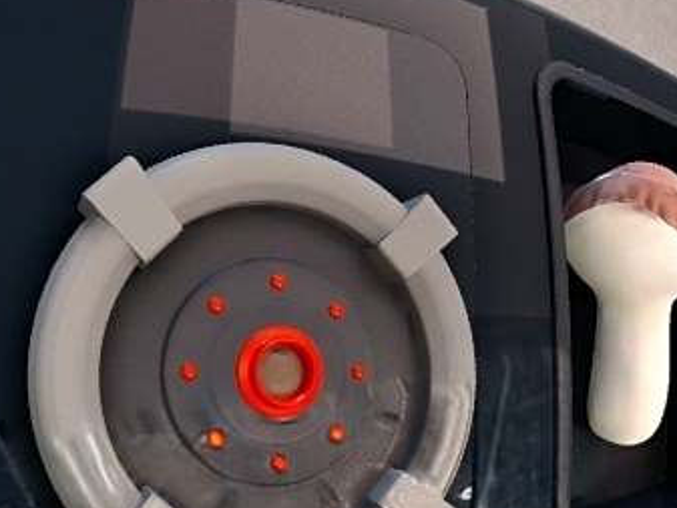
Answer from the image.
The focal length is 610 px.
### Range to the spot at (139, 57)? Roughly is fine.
10 cm.

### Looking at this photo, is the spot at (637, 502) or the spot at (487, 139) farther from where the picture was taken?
The spot at (637, 502).

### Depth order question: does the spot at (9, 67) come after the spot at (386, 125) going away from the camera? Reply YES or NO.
NO.

